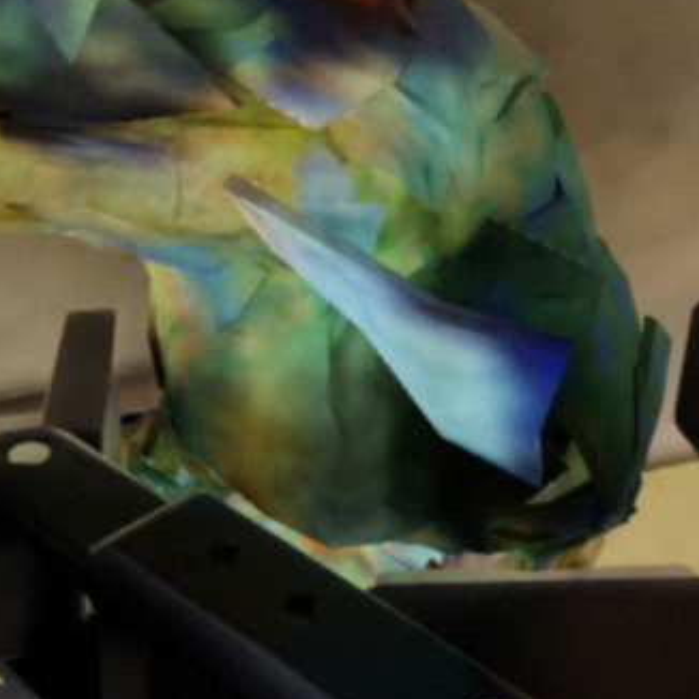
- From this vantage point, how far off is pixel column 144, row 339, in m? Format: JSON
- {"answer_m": 0.203}
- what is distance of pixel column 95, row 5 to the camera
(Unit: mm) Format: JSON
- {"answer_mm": 80}
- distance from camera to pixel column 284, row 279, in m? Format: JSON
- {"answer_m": 0.114}
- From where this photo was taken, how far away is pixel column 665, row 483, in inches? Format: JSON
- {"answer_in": 11.8}
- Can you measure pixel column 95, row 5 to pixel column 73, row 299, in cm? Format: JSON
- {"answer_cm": 11.3}
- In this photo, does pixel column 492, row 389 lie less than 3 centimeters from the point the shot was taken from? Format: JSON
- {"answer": false}
